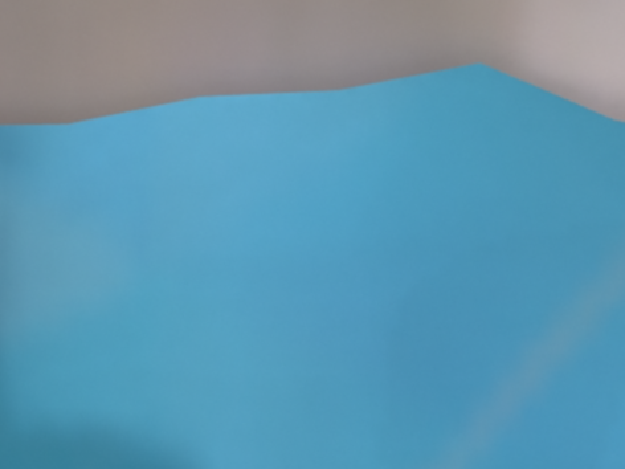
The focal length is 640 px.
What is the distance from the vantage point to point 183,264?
0.107ft

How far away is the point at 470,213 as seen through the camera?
32mm

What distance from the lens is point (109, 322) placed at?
3.4 cm

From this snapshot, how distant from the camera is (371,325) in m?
0.03

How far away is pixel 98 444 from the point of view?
1.41 inches

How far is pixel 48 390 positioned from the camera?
35mm

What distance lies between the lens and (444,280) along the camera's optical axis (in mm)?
32

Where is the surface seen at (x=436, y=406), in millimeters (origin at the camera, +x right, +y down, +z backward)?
(7, 9, -34)

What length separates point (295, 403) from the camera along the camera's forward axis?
0.113 ft

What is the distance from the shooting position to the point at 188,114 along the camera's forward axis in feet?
0.10

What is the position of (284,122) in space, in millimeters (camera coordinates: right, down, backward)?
(-1, -5, -32)

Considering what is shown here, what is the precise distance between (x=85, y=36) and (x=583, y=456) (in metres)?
0.03

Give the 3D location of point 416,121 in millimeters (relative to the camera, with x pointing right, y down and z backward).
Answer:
(5, -6, -31)

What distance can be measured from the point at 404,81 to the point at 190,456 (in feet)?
0.08

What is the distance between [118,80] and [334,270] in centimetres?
1.5
